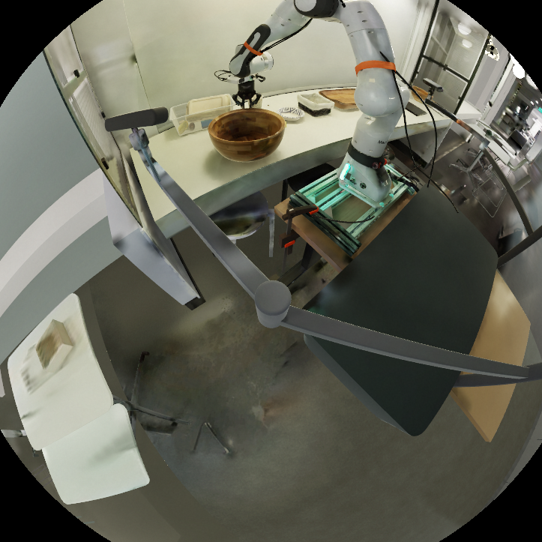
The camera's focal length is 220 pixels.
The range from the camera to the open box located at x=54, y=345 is 49.5 centimetres.
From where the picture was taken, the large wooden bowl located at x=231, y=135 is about 83.4 centimetres away.
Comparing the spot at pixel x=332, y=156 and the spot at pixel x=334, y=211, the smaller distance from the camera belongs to the spot at pixel x=334, y=211.
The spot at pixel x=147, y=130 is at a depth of 89.0 centimetres.
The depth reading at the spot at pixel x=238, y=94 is 76.4 centimetres.
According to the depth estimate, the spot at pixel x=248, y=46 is 45.0 centimetres from the camera.
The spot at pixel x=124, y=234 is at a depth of 63.8 centimetres.
